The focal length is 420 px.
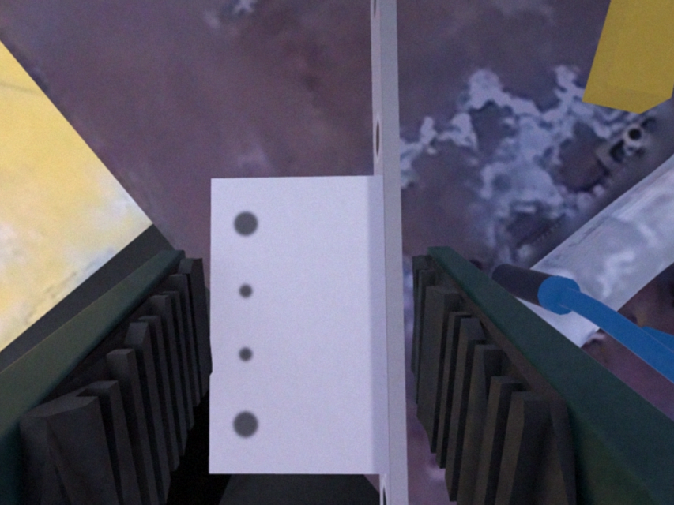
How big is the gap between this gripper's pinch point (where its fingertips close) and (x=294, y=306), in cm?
0.4

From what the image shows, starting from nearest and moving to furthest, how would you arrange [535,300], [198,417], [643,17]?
[535,300] → [643,17] → [198,417]

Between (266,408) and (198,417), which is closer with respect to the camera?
(266,408)

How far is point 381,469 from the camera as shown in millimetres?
79

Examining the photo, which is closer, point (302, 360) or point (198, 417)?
point (302, 360)

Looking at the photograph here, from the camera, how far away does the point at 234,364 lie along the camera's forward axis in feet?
0.262

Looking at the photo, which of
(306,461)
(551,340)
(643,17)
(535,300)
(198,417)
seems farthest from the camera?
(198,417)

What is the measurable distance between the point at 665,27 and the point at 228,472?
0.217 m

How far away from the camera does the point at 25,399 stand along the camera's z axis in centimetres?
3.4

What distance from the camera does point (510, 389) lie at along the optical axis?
3.9 centimetres

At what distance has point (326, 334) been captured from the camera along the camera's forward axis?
80 mm

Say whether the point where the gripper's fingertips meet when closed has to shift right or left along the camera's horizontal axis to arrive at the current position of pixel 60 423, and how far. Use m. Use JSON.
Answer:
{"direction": "left", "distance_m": 0.016}

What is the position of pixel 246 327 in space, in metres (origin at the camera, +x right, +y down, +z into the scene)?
(-0.017, 0.014, 0.080)

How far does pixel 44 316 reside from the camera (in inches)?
20.84

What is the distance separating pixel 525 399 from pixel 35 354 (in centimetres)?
4.5

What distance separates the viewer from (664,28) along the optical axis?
0.561ft

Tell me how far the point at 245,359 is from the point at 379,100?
58 mm

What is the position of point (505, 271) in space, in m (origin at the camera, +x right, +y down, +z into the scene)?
(0.060, 0.007, 0.155)

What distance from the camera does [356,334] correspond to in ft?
0.264

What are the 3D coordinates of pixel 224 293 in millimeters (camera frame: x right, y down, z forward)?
(-22, 8, 81)

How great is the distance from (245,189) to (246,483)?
0.547 meters

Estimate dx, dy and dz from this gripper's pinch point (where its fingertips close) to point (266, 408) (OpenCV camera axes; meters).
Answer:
(-0.008, 0.018, 0.001)

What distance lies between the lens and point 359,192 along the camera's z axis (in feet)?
0.270

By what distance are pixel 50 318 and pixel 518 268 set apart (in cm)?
57.9

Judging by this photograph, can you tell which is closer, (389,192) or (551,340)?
(551,340)

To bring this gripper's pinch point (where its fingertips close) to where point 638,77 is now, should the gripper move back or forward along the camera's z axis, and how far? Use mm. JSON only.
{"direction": "forward", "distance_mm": 91}
